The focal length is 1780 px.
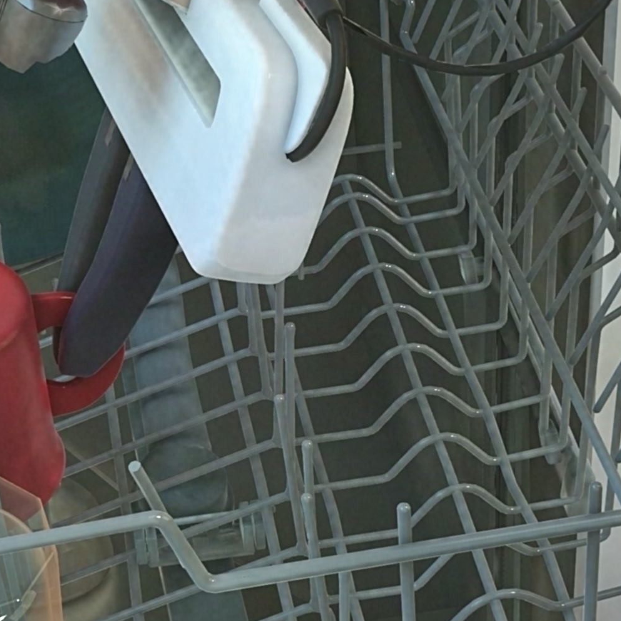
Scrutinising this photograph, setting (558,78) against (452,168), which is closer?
(452,168)

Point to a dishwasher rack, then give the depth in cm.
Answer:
[167, 523], 50.7 cm

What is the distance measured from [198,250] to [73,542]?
0.773m

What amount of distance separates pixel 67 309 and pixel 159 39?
4.49 inches

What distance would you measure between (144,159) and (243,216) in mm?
70

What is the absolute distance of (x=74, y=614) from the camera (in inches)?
50.63

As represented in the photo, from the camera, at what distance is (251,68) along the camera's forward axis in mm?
534

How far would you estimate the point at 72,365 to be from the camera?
2.195 ft

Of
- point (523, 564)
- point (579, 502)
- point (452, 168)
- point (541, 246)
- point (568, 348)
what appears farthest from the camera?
point (523, 564)

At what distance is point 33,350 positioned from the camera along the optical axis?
0.646 meters

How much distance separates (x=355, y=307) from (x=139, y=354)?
0.743m

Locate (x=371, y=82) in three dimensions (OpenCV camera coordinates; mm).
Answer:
(45, -169, 1320)

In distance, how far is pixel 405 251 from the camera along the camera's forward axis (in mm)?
883

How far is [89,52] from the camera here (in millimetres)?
658

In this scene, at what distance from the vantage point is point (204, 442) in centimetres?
76.3

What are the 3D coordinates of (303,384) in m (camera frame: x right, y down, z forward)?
(-0.006, 0.063, 1.517)

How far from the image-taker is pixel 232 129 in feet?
1.766

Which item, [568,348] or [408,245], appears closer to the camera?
[568,348]
